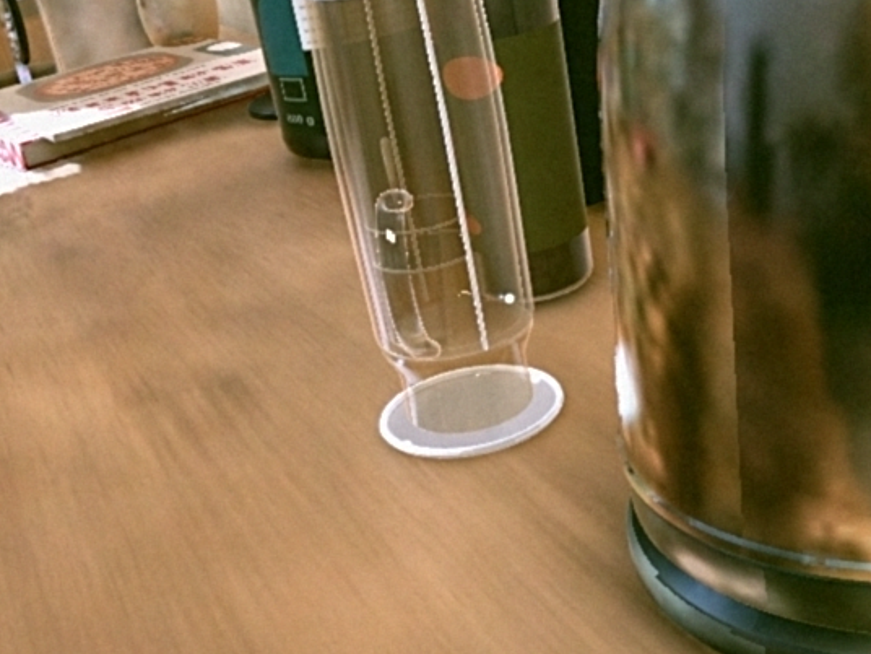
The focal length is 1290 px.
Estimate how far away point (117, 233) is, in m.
0.770
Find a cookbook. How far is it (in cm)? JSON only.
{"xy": [46, 100], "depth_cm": 107.2}
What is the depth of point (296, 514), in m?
0.425
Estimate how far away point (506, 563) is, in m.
0.376
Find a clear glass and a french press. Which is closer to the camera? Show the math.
Clear glass: at (433, 308), depth ~ 41.6 cm
French press: at (17, 38), depth ~ 119.8 cm
Depths: 41.6 < 119.8
Closer to the camera: clear glass
